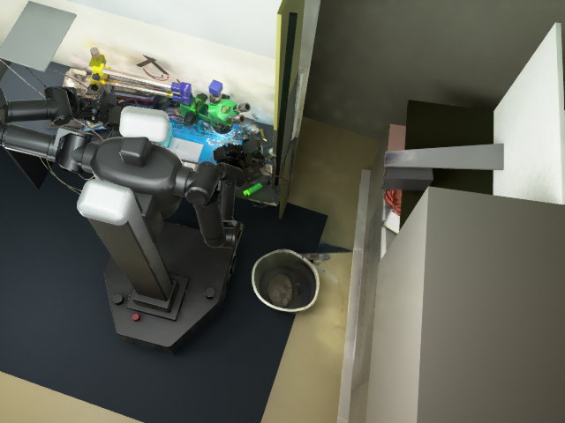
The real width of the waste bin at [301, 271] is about 0.34 metres.
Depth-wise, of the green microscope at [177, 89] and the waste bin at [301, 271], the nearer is the green microscope.
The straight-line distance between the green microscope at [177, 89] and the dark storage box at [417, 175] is 1.02 metres.
